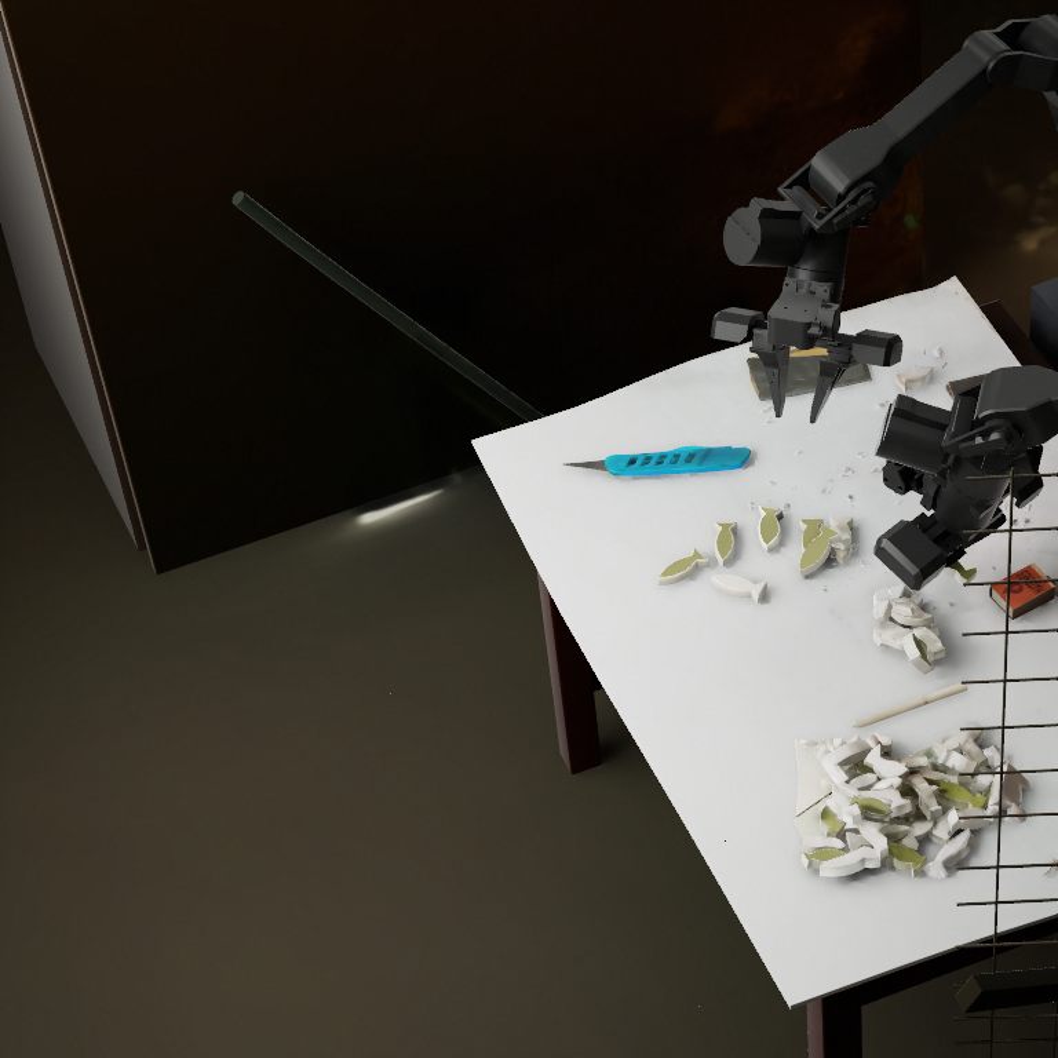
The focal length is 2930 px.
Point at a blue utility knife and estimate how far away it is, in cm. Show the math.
Position in the image: (617, 464)
Edge pixels: (570, 466), (750, 456)
Span in pixels = √((750 − 570)² + (466 − 456)²) = 180 px
Physical span ≈ 19.0 cm
Depth = focal length × physical span / span in pixels = 2930 × 19.0 / 180 = 309.3 cm
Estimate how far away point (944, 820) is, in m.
2.722
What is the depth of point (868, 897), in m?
2.679
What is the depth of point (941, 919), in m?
2.654
